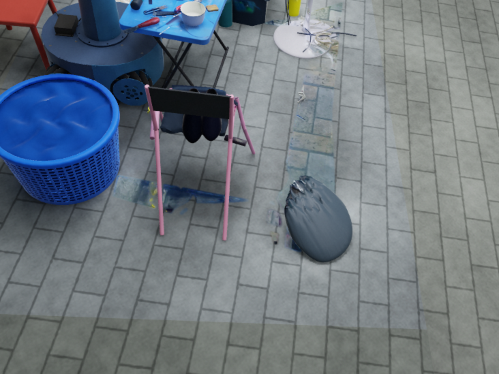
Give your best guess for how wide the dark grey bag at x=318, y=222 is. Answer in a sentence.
The estimated width of the dark grey bag at x=318, y=222 is 36 centimeters.
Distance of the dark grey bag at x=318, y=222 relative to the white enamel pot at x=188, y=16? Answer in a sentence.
The white enamel pot at x=188, y=16 and the dark grey bag at x=318, y=222 are 108 centimeters apart.
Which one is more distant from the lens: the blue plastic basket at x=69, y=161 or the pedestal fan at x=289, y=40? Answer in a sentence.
Of the blue plastic basket at x=69, y=161 and the pedestal fan at x=289, y=40, the one sitting further away is the pedestal fan.
